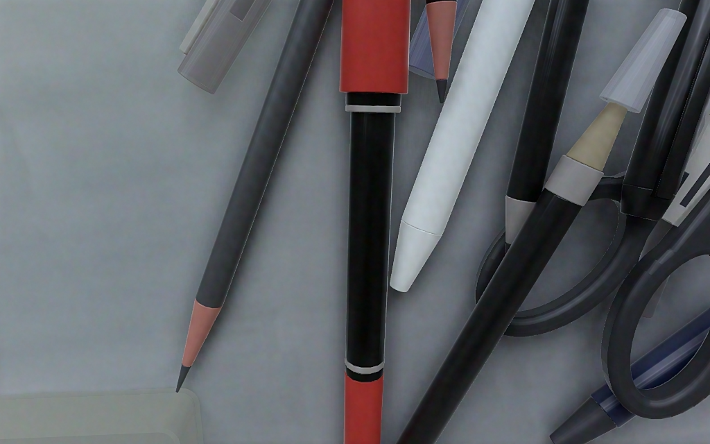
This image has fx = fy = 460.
Query: Depth of the clear pen at pixel x=234, y=17 from the viewer? Report lengths in centimetres.
Result: about 10.1 cm
Query: how far apart the spot at pixel x=448, y=103 and the black pencil at pixel x=444, y=10
Report lengths in centimetres.
Result: about 2.1 cm
Query: Let me know the depth of the white pen at pixel x=458, y=136. Report lengths in centimetres.
Result: about 10.7 cm
